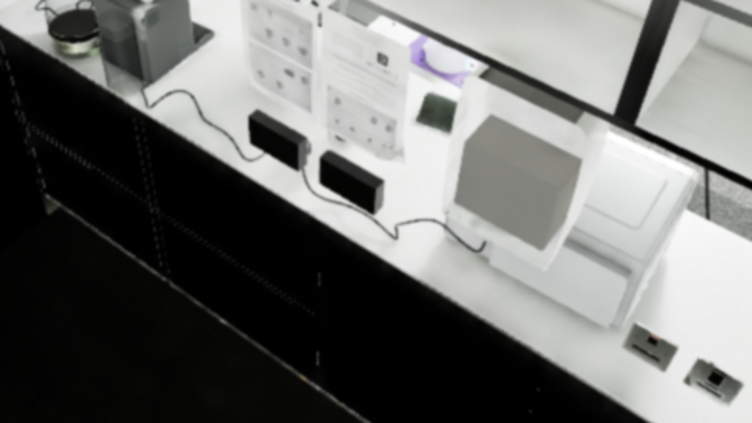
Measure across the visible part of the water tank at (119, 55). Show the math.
Physical span: about 24.0 cm
Opposite edges: (112, 9), (126, 97)
Span in pixels = sqrt((126 - 112)^2 + (97 - 9)^2) = 89 px
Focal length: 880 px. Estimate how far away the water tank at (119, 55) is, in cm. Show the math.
Depth = focal length * physical span / span in pixels = 880 * 24.0 / 89 = 237.3 cm
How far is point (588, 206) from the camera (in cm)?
180.4
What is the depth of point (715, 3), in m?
1.17
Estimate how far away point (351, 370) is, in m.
2.41
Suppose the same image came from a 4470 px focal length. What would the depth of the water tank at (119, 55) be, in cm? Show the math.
Depth = focal length * physical span / span in pixels = 4470 * 24.0 / 89 = 1205.4 cm
